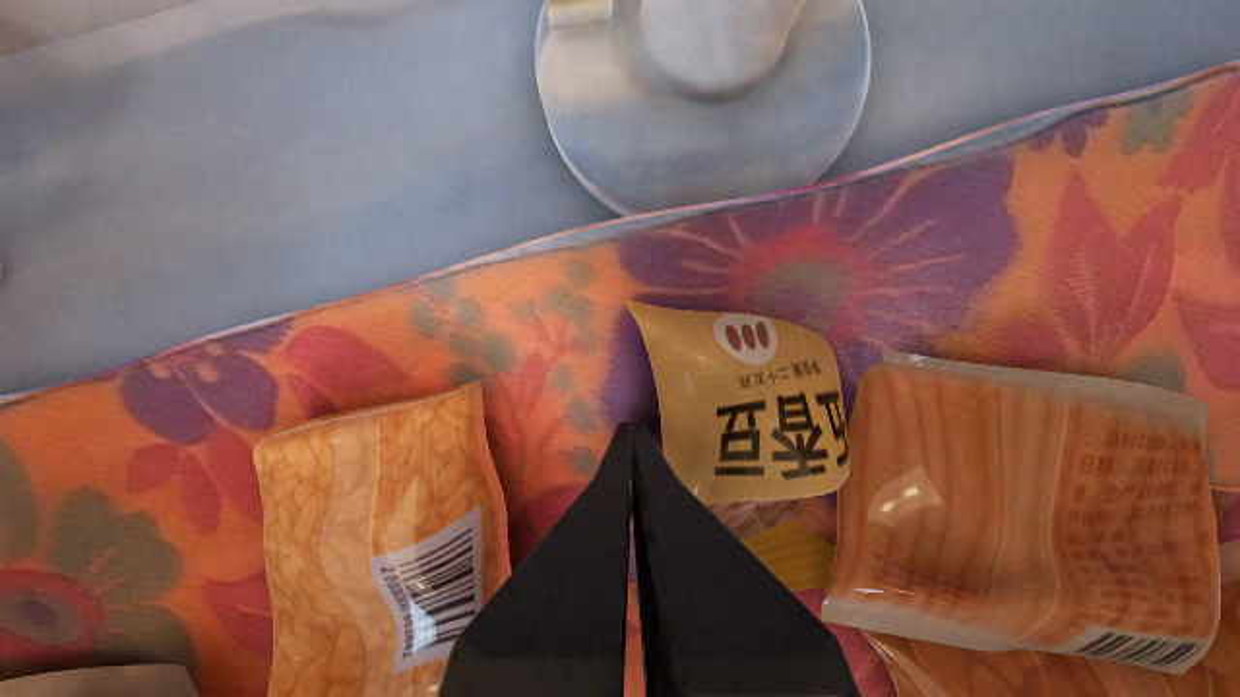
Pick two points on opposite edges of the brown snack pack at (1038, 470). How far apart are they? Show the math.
Real size ≈ 7.5 cm
Opposite edges: (1016, 648), (1051, 371)
Size in the image = √((1051 − 1016)² + (648 − 371)²) = 279 px
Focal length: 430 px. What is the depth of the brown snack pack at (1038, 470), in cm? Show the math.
Depth = focal length × real size / size in the image = 430 × 7.5 / 279 = 11.6 cm
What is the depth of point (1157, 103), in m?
0.122
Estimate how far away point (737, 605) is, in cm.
5.5
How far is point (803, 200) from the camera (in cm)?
11.3
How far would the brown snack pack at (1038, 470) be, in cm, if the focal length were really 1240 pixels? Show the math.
Depth = focal length × real size / size in the image = 1240 × 7.5 / 279 = 33.3 cm
